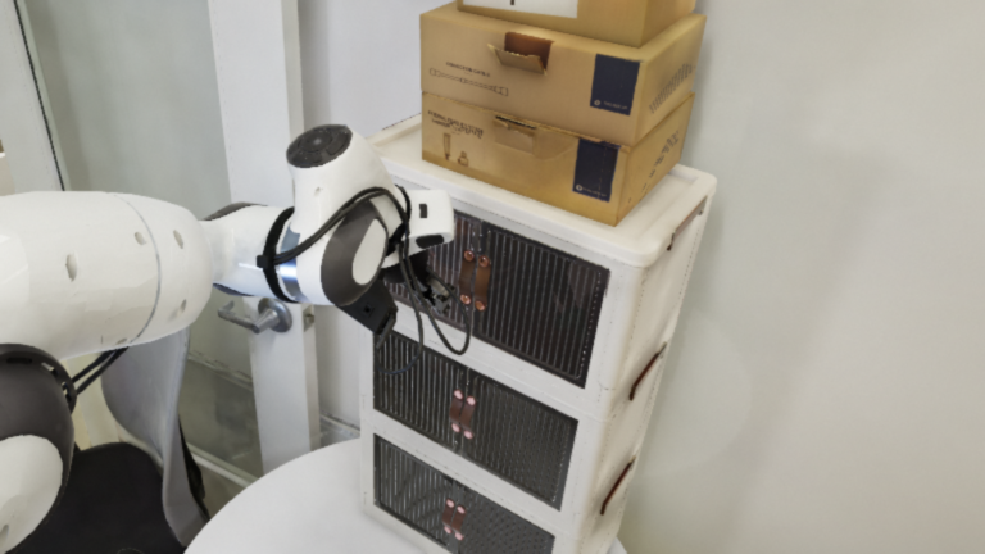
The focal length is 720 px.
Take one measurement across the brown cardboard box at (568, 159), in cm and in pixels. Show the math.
Actual size ≈ 37.9 cm
Endpoints: (422, 159), (679, 159)
Size in the image = 679 − 422 = 257 px
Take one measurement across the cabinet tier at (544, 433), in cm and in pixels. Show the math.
Actual size ≈ 48.8 cm
Endpoints: (376, 427), (643, 438)
Size in the image = √((643 − 376)² + (438 − 427)²) = 267 px
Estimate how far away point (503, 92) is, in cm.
93.5
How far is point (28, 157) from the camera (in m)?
1.776
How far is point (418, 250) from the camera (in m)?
0.831
